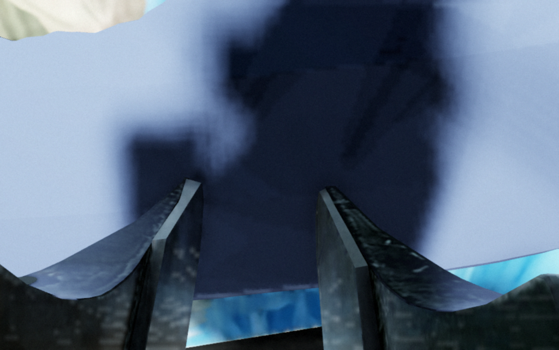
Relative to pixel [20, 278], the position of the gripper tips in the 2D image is higher.
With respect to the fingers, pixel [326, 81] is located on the right.
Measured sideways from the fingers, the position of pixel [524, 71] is 6.9 cm right.
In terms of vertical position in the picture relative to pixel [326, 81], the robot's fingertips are further down.
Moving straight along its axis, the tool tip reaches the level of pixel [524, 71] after 2.1 cm.
